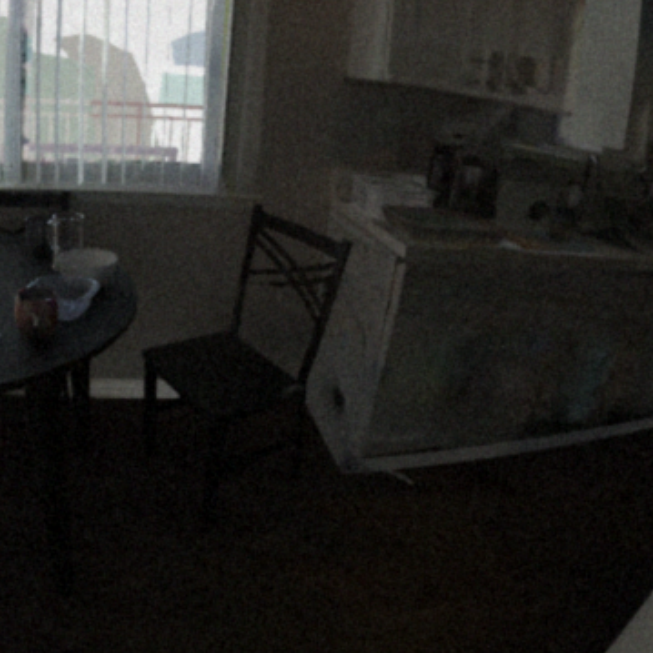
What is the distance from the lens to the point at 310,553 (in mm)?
1722

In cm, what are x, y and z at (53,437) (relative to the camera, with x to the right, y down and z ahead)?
(-57.9, 24.9, 114.5)

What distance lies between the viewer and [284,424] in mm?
2343

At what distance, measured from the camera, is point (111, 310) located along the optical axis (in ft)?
4.361

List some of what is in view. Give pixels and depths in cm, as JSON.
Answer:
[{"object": "reddish mug", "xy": [28, 310], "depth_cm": 107.8}]

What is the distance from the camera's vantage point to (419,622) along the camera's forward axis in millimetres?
1534

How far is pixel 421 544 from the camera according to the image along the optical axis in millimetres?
1837

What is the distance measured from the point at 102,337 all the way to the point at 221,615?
833mm

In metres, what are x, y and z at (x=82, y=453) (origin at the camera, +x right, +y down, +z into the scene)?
(-0.852, 0.468, 1.917)

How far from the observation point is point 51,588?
1367mm

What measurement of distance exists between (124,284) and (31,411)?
19.13 inches

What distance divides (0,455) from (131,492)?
504mm

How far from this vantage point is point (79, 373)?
5.849 ft

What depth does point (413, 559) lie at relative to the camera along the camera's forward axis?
177.1cm

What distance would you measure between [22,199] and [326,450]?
147.0 centimetres
